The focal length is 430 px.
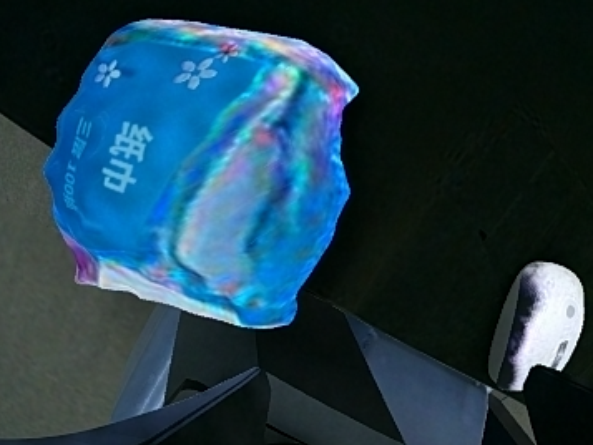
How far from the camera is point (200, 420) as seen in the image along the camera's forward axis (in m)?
0.070

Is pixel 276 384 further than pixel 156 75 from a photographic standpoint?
Yes

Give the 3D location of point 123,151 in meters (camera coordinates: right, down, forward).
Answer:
(-0.067, -0.028, 0.158)

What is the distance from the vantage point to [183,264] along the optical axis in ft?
0.582

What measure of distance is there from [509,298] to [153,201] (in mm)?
218

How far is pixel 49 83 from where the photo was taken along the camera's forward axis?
0.185 metres

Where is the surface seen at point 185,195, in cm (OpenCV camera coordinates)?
(-4.3, -1.1, 16.5)

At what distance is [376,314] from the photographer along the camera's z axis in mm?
246

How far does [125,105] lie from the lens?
15.8cm

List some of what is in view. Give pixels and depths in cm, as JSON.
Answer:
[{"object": "white computer mouse", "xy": [547, 312], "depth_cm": 22.7}, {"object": "blue tissue pack", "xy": [180, 201], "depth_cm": 16.5}]

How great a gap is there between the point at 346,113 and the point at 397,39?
0.047m

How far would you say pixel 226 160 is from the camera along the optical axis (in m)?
0.167

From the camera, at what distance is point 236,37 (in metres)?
0.178

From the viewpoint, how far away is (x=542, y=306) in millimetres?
229

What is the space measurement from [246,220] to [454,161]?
4.75 inches

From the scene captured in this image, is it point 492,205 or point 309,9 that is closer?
point 309,9

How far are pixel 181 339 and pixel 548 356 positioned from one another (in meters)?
0.353
